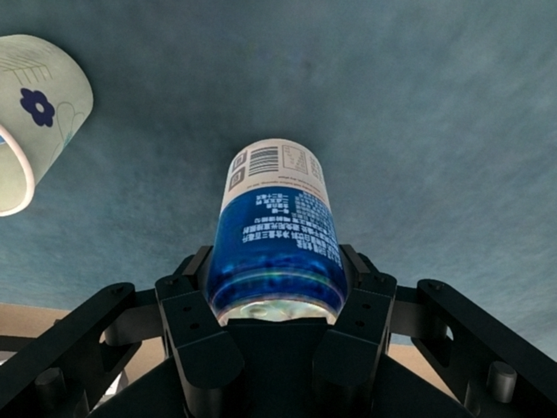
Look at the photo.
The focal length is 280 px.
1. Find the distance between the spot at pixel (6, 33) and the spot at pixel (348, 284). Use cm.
23.2 centimeters
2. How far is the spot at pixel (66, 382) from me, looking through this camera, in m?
0.071 meters
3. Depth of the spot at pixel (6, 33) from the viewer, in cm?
15.8 centimeters
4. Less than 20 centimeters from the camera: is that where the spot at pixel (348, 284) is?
Yes
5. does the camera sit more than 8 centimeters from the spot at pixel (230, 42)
Yes
